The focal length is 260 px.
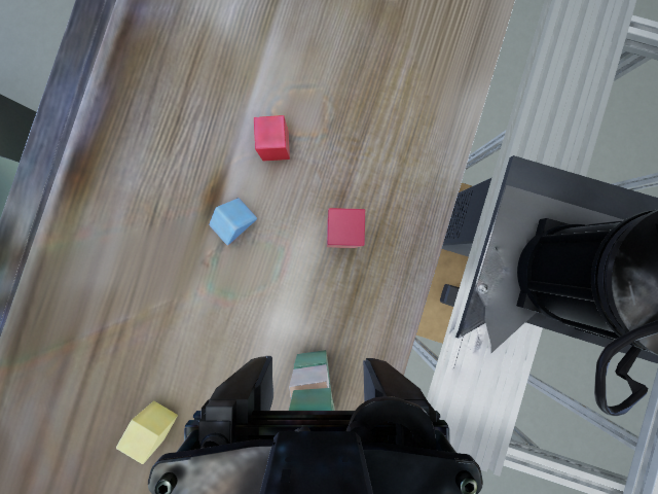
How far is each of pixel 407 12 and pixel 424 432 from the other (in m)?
0.36

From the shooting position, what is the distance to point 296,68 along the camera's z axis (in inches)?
10.43

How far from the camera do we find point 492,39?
0.27 m

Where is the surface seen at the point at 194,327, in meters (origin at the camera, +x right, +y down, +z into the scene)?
(-0.137, 0.082, 0.255)

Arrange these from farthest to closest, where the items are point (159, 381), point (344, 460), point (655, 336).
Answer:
1. point (159, 381)
2. point (655, 336)
3. point (344, 460)

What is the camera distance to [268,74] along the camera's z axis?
0.26m

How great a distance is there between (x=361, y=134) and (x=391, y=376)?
8.95 inches

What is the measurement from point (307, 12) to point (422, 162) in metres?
0.20

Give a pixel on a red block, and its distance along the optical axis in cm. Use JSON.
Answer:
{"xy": [346, 234], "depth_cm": 19.9}

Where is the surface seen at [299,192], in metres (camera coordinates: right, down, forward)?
(-0.030, -0.055, 0.261)

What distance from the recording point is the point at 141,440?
8.68 inches

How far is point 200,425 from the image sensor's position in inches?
3.58

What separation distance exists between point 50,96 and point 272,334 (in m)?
0.34

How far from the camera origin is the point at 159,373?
0.829 ft

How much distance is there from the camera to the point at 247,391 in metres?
0.10

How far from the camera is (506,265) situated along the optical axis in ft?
0.82

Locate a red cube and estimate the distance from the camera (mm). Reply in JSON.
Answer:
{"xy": [271, 141], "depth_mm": 231}

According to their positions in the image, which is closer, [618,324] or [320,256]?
[618,324]

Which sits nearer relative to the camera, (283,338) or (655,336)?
(655,336)

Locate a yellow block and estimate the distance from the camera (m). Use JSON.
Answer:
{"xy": [138, 434], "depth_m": 0.220}

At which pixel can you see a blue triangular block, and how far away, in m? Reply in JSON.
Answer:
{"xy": [234, 214], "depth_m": 0.245}
